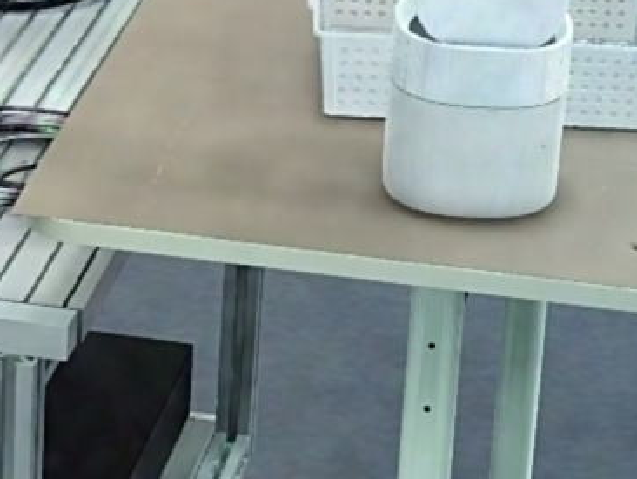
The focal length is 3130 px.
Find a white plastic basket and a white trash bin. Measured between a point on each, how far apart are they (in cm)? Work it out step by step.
White plastic basket: at (623, 70), depth ≈ 248.8 cm
White trash bin: at (456, 107), depth ≈ 229.6 cm
Gap in the image plane ≈ 12.7 cm
Depth gap = 248.8 − 229.6 = 19.2 cm
Distance = √(gap in the image plane² + depth gap²) = √(12.7² + 19.2²) = 23.0 cm
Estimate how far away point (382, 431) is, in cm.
386.1
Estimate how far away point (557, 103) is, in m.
2.33
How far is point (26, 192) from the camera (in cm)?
231.1
